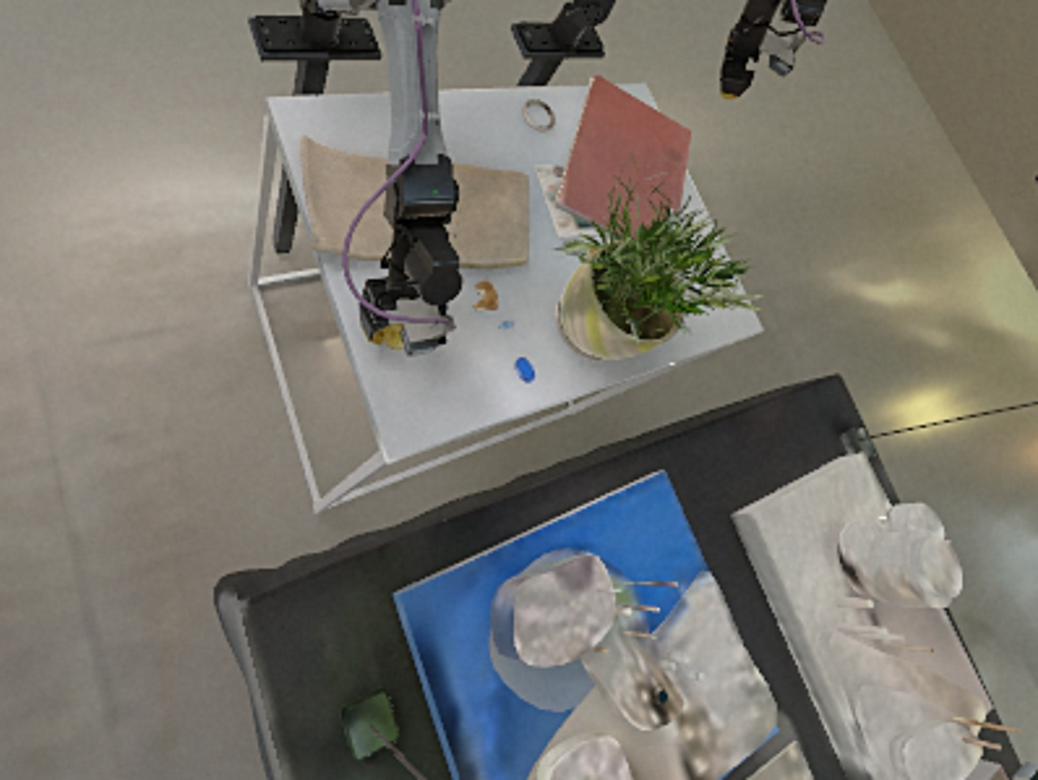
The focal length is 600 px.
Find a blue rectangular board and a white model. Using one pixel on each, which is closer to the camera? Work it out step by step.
Blue rectangular board: at (590, 708), depth ≈ 82.8 cm
White model: at (861, 556), depth ≈ 102.3 cm
Compare the depths: 82.8 < 102.3
Closer to the camera: blue rectangular board
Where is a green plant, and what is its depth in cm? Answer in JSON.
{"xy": [595, 306], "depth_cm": 89.3}
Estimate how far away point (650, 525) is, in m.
0.967
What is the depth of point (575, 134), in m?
1.209
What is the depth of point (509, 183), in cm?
108.6
